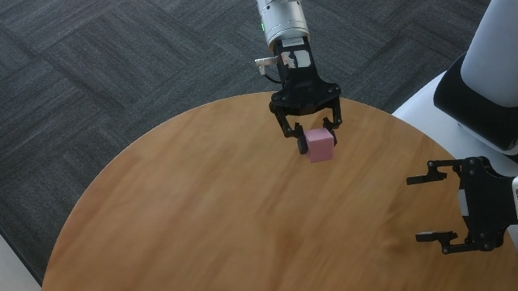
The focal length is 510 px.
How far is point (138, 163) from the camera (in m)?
0.746
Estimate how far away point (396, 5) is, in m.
2.044
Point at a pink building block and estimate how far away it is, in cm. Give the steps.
Location: (317, 149)
Endpoints: (316, 129), (321, 161)
Apparent size = √((321 − 316)² + (161 − 129)²) = 32 px
Physical size ≈ 4.1 cm
Distance = focal length × physical size / apparent size = 510 × 4.1 / 32 = 65.3 cm
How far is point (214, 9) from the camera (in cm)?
211.9
